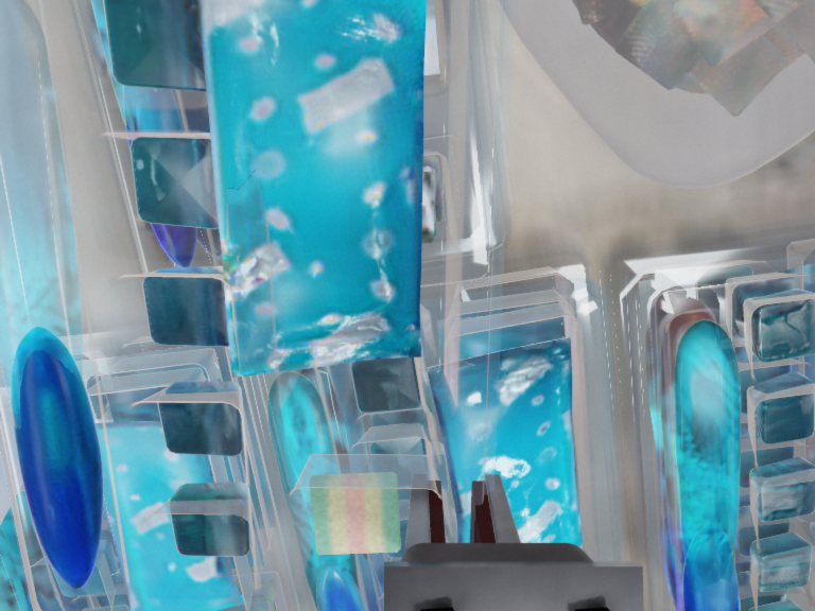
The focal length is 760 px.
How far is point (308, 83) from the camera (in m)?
0.136
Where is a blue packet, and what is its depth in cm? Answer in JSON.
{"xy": [332, 208], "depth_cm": 14.6}
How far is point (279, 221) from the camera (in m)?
0.147
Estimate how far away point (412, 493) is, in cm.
16.7
